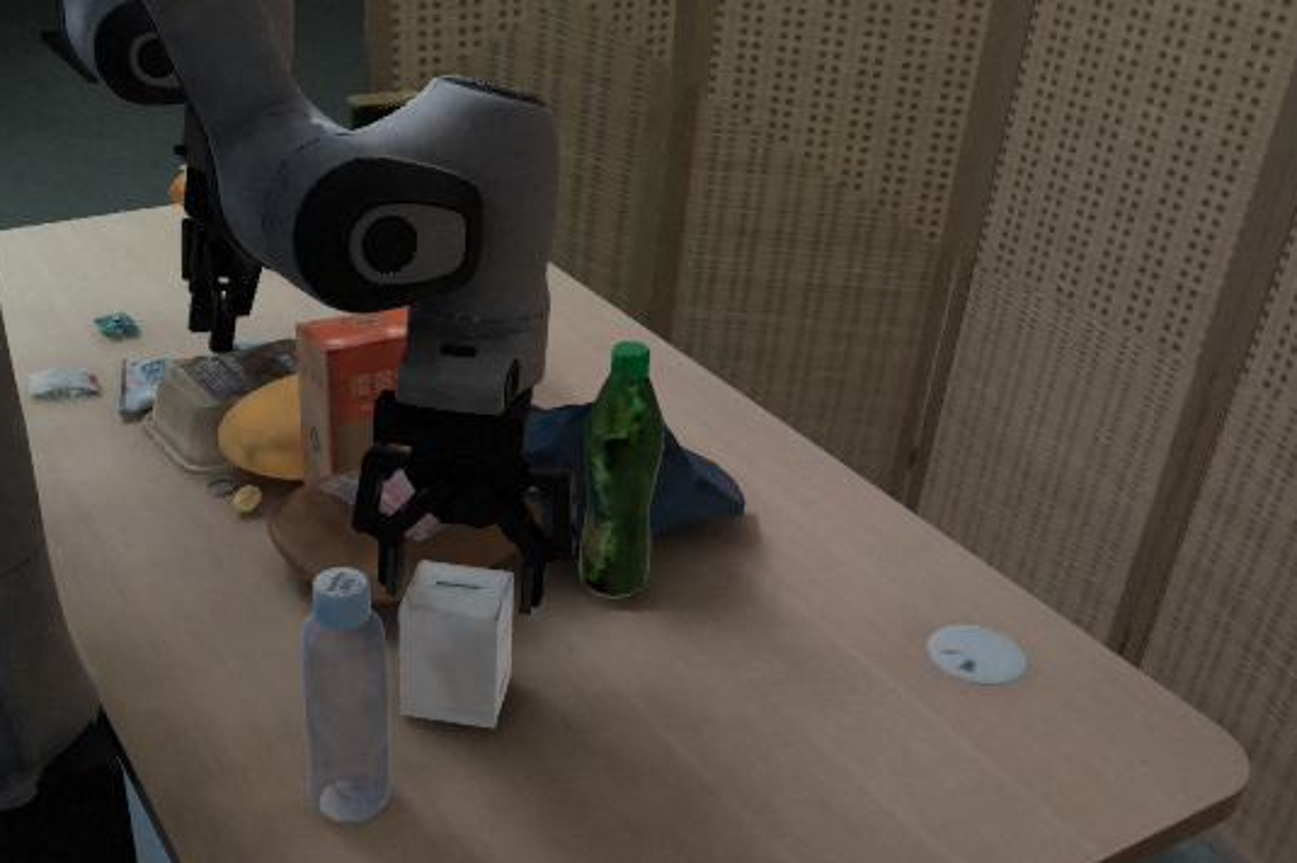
1. Estimate the white box at (442, 609)'s real width, not how big it looks in the image. Measure in cm.
8.0 cm.
2. Determine whether the clear water bottle at (335, 786) is wider than 7 cm.
No.
3. Depth to the green bottle at (624, 427), please. Measure in cm.
103.1 cm.
4. What's the length of the vector from the green bottle at (624, 427) to the white box at (442, 609)? Measure in cm.
20.1 cm.
5. How far away does the white box at (442, 609) sit from the point where this was shot? Measure in cm.
93.9 cm.
